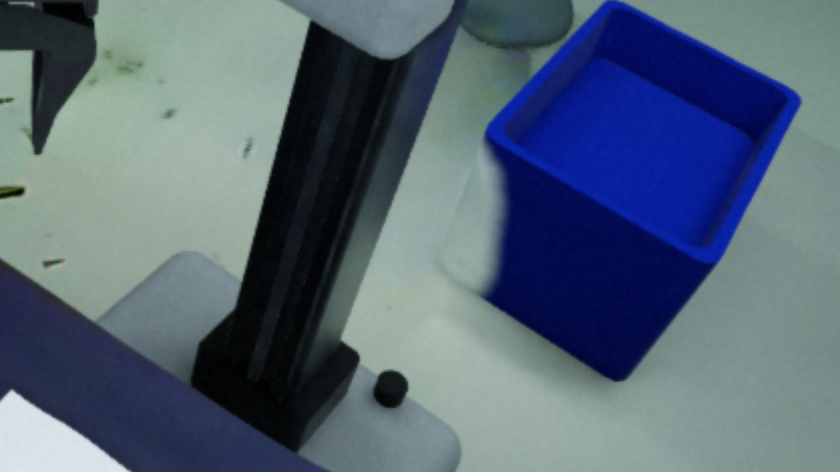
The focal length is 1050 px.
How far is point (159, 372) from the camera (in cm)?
62.7
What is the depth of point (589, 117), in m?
1.829
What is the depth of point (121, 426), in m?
0.593
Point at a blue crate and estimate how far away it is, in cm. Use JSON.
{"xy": [549, 181], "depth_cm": 156.2}
